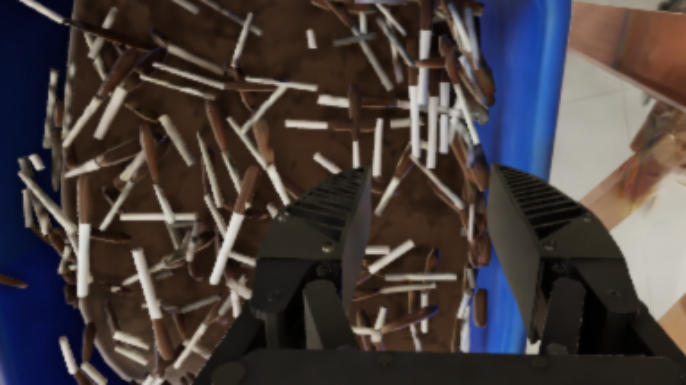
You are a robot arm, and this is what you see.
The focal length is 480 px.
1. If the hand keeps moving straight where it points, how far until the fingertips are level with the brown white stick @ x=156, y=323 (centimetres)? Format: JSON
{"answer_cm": 3.7}
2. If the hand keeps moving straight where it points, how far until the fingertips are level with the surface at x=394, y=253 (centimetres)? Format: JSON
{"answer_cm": 6.2}
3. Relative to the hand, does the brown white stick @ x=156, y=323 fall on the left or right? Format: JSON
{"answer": "left"}
